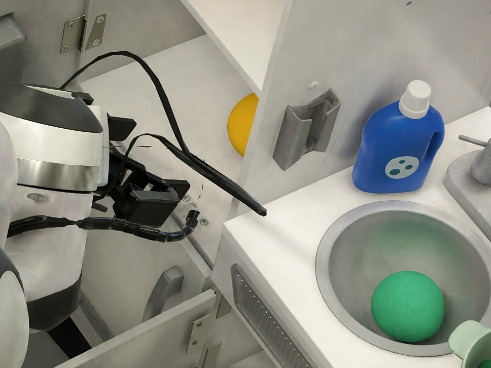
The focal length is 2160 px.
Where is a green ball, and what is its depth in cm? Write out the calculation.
Pixel: (418, 305)
Edges: (370, 306), (444, 306)
Span in the image = 444 − 370 = 74 px
Real span ≈ 6.4 cm
Depth = focal length × real span / span in the image = 2160 × 6.4 / 74 = 186.8 cm
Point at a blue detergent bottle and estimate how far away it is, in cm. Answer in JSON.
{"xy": [406, 162], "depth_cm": 187.1}
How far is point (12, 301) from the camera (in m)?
1.197
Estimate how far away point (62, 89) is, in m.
1.623
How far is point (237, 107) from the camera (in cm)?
199.5
